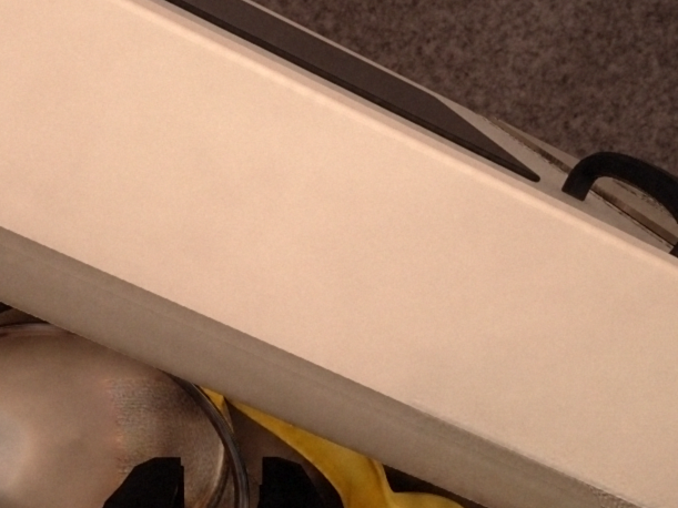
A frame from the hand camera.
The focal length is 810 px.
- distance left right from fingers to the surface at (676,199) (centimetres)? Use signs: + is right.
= 12.7
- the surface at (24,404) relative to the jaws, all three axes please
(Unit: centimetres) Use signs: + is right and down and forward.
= -5.8, -1.6, 2.6
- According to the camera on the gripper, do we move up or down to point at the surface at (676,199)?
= up
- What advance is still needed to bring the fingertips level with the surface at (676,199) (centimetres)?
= 3.5
